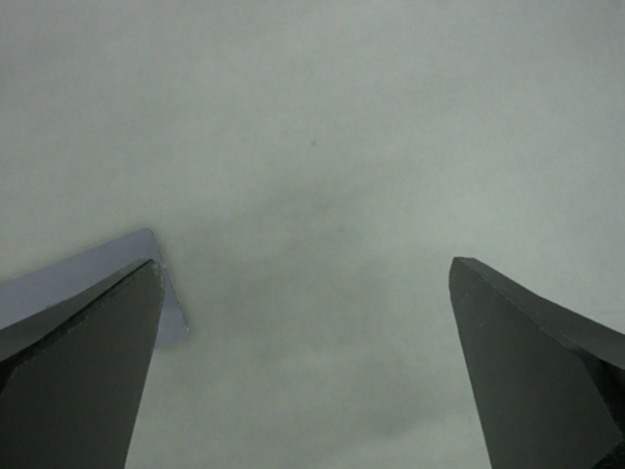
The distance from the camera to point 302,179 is 9 inches.
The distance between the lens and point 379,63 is 9 inches.
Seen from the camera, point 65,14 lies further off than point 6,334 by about 6 inches.
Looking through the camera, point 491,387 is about 5 inches away.
